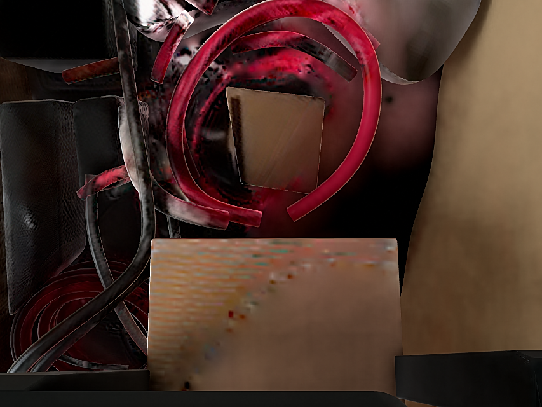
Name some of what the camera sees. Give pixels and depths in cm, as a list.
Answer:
- small brown box (281, 161): 12.8 cm

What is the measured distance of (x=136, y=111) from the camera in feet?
0.341

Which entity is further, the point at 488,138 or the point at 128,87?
the point at 488,138

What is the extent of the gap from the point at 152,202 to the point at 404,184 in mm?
125

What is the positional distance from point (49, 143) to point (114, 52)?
0.157 feet

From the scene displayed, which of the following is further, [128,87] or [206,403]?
[128,87]

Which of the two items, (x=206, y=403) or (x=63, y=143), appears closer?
(x=206, y=403)

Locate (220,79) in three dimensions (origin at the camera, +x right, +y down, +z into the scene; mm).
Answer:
(-24, -60, 158)

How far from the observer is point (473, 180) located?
133mm

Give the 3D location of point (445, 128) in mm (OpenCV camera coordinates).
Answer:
(81, -35, 156)

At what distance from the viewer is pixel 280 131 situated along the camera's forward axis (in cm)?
12.5

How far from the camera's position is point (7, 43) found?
118 mm

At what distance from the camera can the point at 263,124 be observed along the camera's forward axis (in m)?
0.124

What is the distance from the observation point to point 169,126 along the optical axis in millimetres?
118

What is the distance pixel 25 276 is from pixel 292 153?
136 mm

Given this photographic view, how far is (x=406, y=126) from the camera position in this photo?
16.4 centimetres

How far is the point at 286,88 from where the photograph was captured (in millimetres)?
159

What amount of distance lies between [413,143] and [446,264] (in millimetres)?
59
